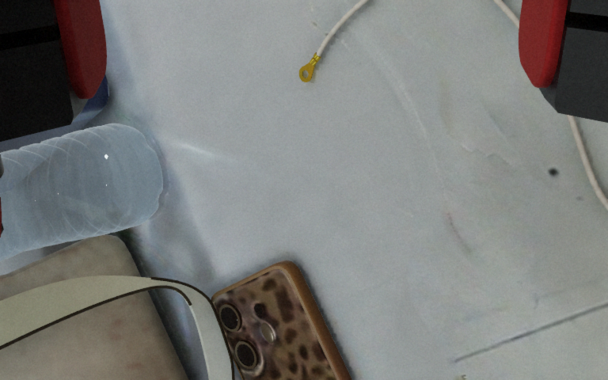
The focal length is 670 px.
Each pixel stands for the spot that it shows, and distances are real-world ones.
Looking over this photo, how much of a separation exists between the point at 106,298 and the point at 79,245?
0.070m

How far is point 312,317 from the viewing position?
340mm

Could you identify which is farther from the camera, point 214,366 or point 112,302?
point 112,302

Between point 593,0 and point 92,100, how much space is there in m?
0.335

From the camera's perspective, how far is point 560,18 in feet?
0.421

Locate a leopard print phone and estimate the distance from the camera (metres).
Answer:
[262,347], 0.367 metres

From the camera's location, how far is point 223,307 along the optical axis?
37.7 cm

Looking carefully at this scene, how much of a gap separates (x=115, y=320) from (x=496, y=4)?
28.2 cm

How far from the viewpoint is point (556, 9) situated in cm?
12.8

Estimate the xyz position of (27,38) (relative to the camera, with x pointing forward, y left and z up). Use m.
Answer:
(0.130, 0.054, 0.030)

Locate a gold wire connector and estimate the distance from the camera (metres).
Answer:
(310,69), 0.314 metres

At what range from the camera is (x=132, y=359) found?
1.309 feet

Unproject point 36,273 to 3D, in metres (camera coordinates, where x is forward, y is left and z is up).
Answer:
(0.385, 0.154, -0.048)

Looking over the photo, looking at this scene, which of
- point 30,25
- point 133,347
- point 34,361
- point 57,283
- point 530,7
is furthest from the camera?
point 133,347

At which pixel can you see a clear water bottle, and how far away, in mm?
[98,184], 365 mm

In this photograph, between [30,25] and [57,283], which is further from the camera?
[57,283]

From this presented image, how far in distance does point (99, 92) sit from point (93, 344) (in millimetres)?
151

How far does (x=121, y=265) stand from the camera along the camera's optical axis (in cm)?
41.9

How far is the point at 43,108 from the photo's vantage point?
132 mm

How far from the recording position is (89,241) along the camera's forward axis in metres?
0.416
